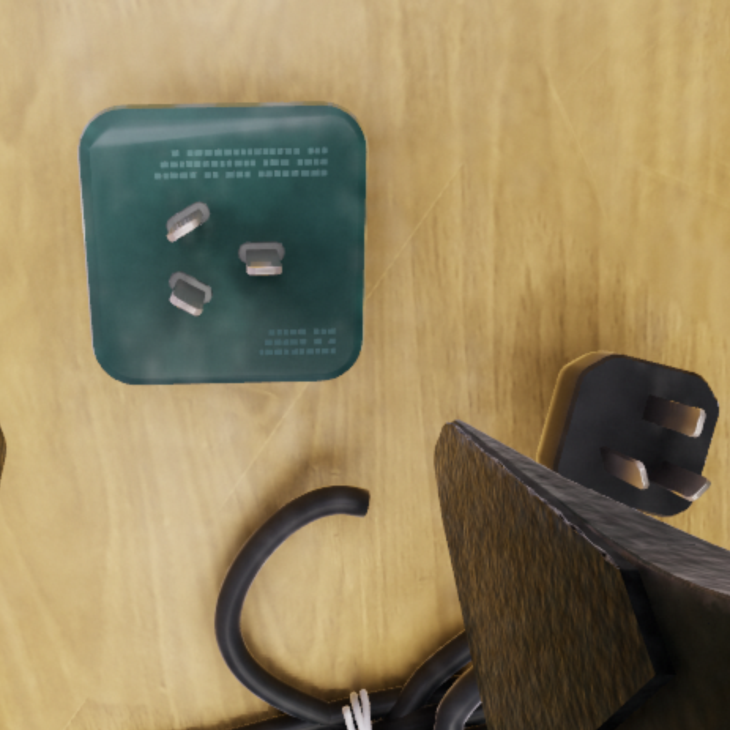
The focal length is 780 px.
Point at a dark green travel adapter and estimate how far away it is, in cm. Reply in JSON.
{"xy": [229, 189], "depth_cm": 15.2}
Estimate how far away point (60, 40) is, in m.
0.20
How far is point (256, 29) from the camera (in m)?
0.20
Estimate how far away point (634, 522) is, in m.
0.09
